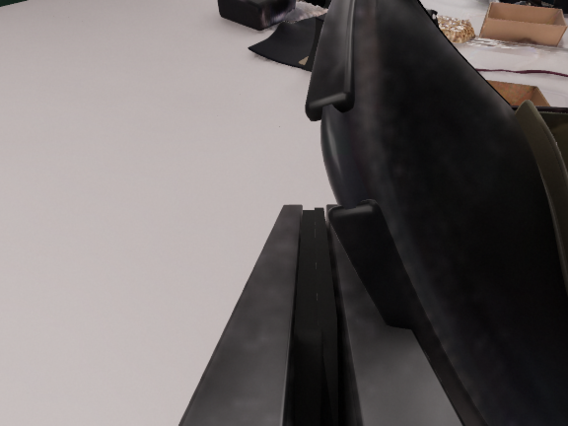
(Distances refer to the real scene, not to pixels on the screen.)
point-to-point distance the spot at pixel (180, 103)–the spot at pixel (551, 242): 51.8 cm
the spot at pixel (191, 28) camera distance: 81.4 cm
the spot at pixel (296, 8) depth value: 82.9 cm
the spot at pixel (551, 242) depth estimate: 12.5 cm
measured depth of the spot at pixel (503, 407): 6.2 cm
less depth (the spot at pixel (10, 348) vs the spot at pixel (180, 103)): the spot at pixel (10, 348)
the spot at pixel (207, 293) distance from viewpoint: 28.7 cm
real distance the spot at pixel (207, 293) to the spot at pixel (191, 28): 73.5 cm
